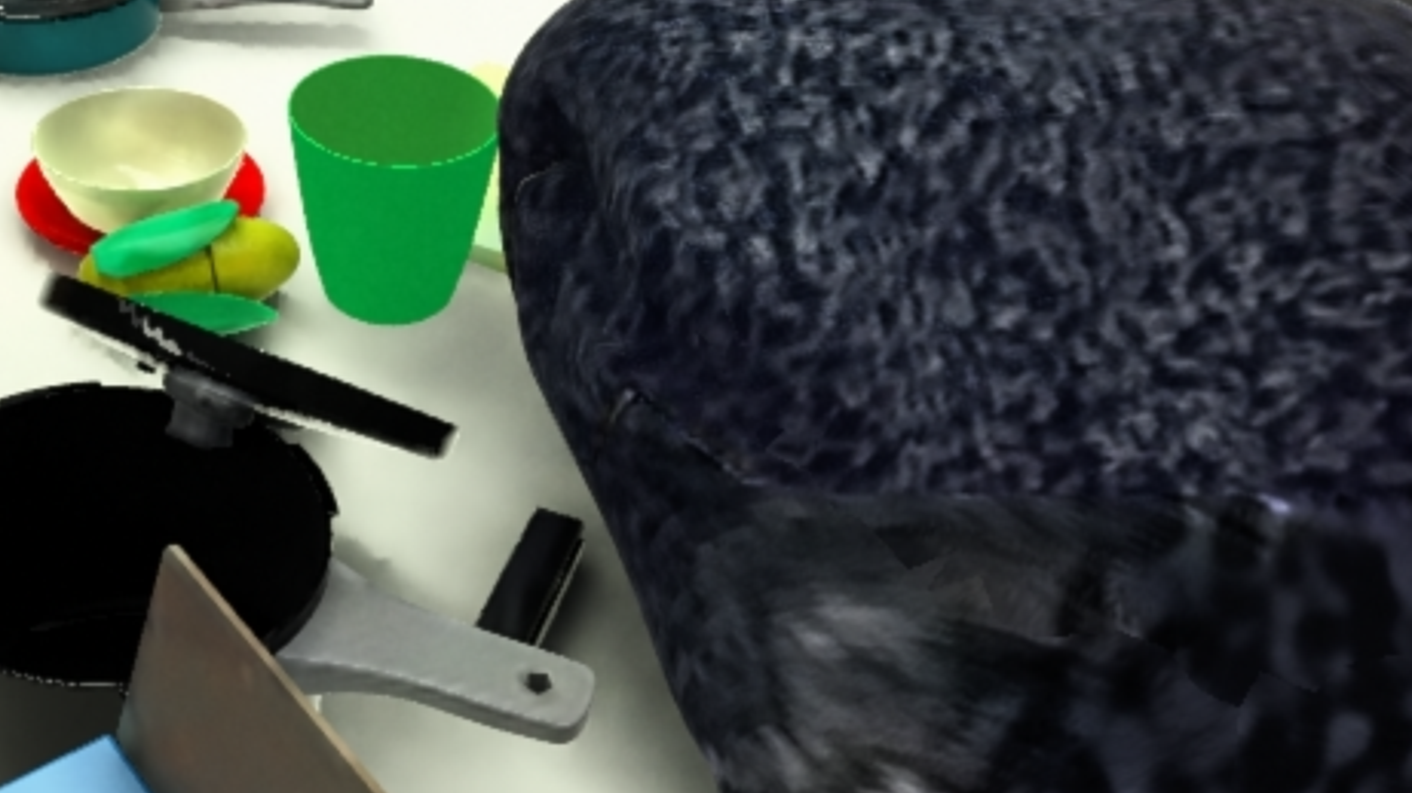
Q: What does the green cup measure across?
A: 6.7 centimeters
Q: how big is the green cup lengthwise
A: 10.1 centimeters
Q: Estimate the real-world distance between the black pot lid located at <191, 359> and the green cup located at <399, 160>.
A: 25.8 centimeters
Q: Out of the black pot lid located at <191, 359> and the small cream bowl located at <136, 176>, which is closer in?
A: The black pot lid
